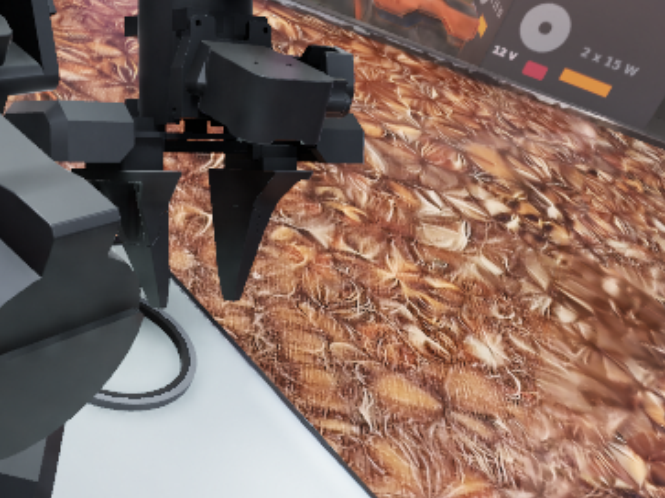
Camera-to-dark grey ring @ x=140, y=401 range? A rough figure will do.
0.55 meters
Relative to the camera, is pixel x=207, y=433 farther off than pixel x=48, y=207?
yep
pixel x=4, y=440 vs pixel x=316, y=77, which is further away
pixel x=316, y=77
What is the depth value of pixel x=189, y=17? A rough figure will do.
0.54 meters
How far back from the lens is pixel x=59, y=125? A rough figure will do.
0.50 meters
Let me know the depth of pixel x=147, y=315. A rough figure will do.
0.61 meters
